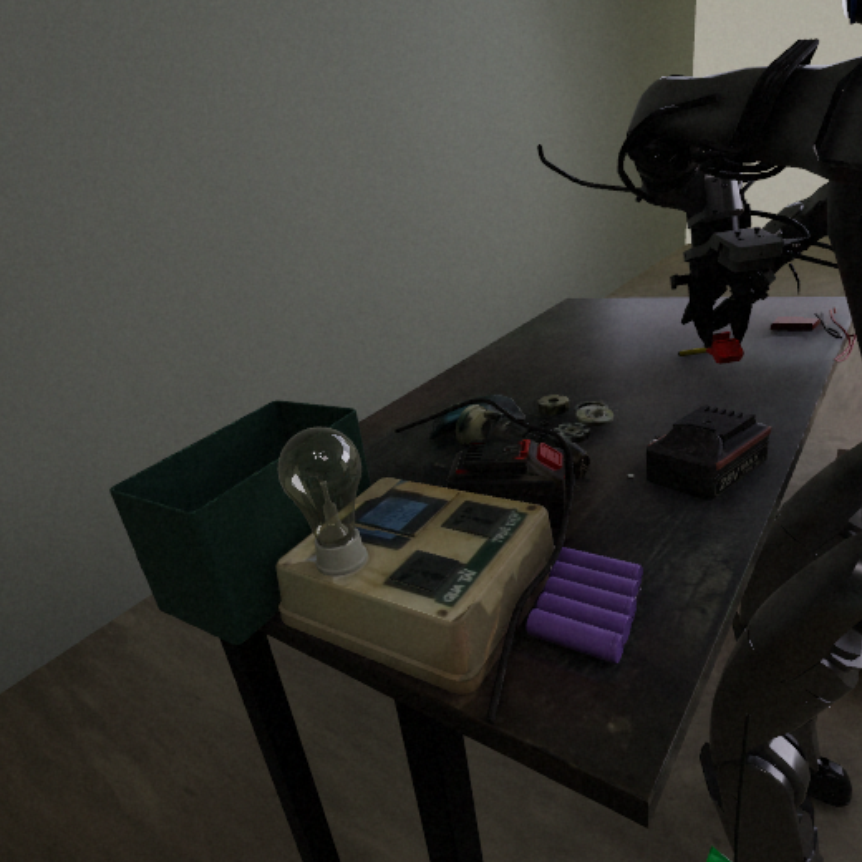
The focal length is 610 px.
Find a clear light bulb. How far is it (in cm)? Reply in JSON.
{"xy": [320, 453], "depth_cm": 40.9}
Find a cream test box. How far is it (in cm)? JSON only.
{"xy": [420, 577], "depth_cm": 43.2}
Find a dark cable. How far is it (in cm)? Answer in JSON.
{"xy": [541, 577], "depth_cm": 45.7}
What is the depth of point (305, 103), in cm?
205.6
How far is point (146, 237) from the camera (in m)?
1.709
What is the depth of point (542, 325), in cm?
117.1
